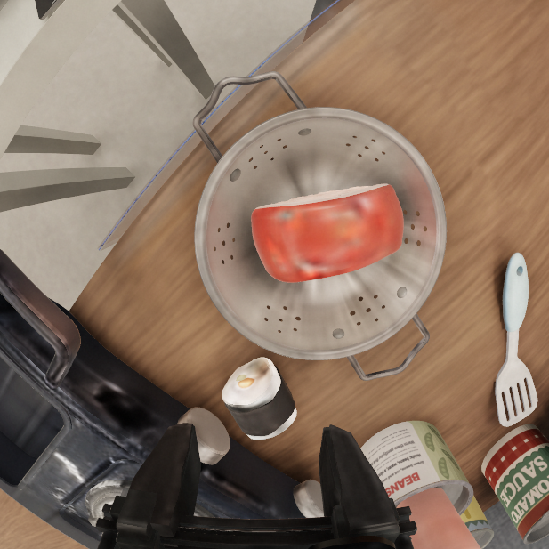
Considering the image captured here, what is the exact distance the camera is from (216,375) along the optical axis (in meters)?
0.180

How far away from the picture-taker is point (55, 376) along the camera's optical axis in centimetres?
12.7

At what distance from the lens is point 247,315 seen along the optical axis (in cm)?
13.4

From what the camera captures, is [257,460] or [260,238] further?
[257,460]

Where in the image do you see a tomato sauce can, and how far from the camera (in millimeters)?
(516, 480), 173 millimeters

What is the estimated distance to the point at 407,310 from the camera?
13.2 cm

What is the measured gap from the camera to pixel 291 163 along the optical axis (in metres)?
0.135

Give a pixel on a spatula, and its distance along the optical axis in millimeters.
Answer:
(515, 307), 162 millimeters

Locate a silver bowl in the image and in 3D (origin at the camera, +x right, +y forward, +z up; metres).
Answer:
[243,288], at (-0.013, 0.140, -0.006)

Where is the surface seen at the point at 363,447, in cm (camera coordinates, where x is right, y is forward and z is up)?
(5.9, 19.8, -11.2)

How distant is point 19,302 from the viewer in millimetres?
116

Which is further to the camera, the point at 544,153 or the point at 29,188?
the point at 29,188

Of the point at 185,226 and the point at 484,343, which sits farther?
the point at 484,343

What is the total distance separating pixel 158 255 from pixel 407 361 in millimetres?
126

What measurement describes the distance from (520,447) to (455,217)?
18.8cm

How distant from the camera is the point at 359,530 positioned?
0.239 feet

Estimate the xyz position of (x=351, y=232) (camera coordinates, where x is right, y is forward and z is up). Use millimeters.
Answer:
(26, 115, 14)

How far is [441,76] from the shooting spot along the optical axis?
137mm

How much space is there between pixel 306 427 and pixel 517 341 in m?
0.145

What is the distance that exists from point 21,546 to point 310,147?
1.859ft
